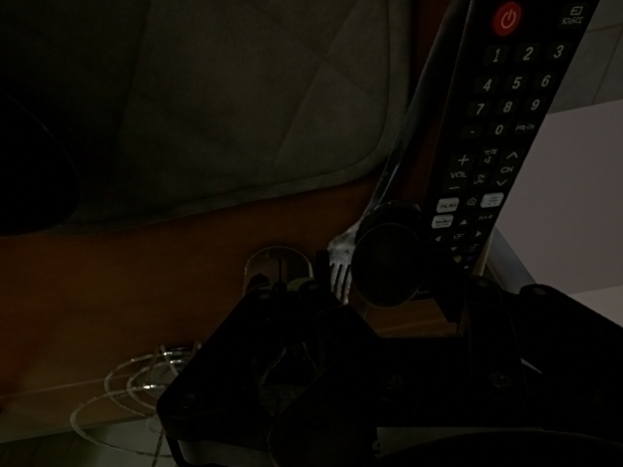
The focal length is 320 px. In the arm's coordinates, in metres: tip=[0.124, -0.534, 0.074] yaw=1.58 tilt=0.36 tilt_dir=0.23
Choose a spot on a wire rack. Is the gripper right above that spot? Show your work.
Wire rack: pixel (148, 374)
Going straight down, the gripper lands at: (370, 240)
Offset right in the image ~ -0.150 m
Offset up in the image ~ -0.081 m
Image right, in the arm's axes = (cos(yaw), sin(yaw)) = (cos(1.58), sin(1.58)) = (-0.009, 1.000)
Image up, in the arm's axes = (-sin(yaw), cos(yaw)) = (-1.000, -0.009)
Move = offset right * image right + offset up * image up = -0.150 * (-0.009, 1.000) + (-0.081) * (-1.000, -0.009) = (0.082, -0.149) m
New position = tip + move = (0.124, -0.534) + (0.082, -0.149) = (0.206, -0.683) m
Length of the move = sqrt(0.082**2 + (-0.149)**2) = 0.170 m
Lined up (within 0.02 m)? 0.170 >= 0.02, so no
